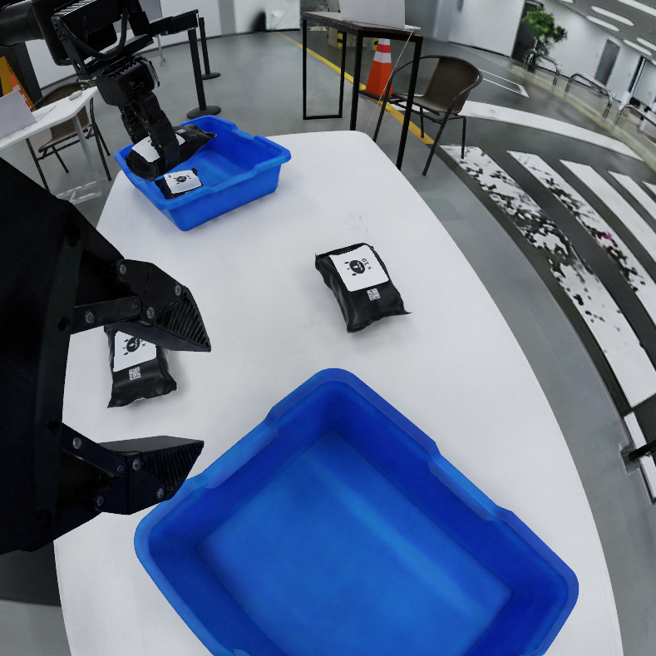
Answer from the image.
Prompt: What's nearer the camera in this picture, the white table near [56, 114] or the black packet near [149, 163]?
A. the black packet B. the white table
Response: A

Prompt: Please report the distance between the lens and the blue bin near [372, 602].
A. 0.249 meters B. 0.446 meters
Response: A

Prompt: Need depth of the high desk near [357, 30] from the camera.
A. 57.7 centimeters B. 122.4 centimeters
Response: B

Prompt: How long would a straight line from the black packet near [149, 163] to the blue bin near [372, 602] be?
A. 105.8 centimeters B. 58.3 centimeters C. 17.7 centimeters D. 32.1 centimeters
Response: B

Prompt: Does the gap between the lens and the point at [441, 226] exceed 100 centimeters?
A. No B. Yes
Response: A

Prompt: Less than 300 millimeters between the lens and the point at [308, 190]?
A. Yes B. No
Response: B

